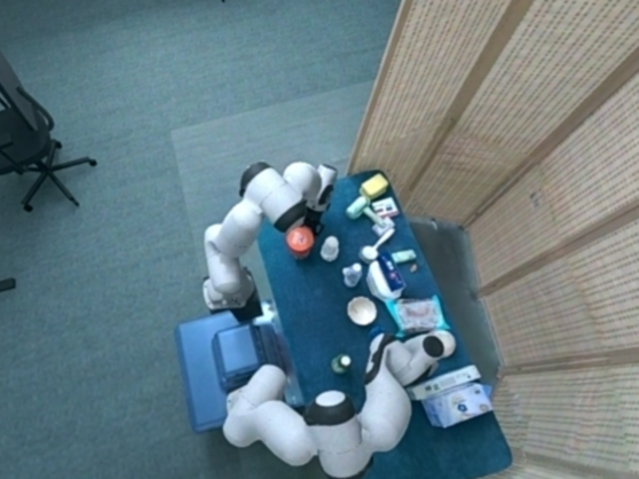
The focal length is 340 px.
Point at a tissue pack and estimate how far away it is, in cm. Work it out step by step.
Position in the image: (470, 402)
Edge pixels: (427, 415), (489, 392)
Apparent size = sqrt((489 - 427)**2 + (415 - 392)**2) = 66 px
Physical size ~ 24.0 cm
Depth = focal length * physical size / apparent size = 340 * 24.0 / 66 = 123.6 cm
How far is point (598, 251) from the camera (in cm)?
136.7
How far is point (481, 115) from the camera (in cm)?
154.2
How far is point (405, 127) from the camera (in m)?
1.538
